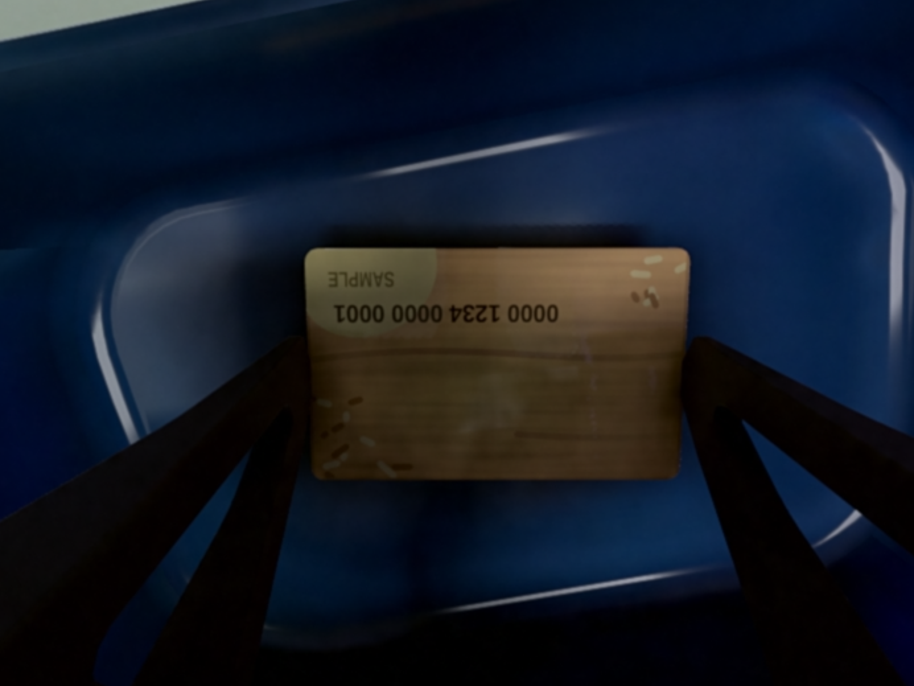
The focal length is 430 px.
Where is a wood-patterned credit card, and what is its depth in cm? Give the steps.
Position in the image: (506, 409)
Edge pixels: (310, 364), (681, 364)
Apparent size = 681 − 310 = 371 px
True size ≈ 8.6 cm
Depth = focal length × true size / apparent size = 430 × 8.6 / 371 = 10.0 cm
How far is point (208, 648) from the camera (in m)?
0.070
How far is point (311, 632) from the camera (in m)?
0.143
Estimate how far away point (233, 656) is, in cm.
6.9
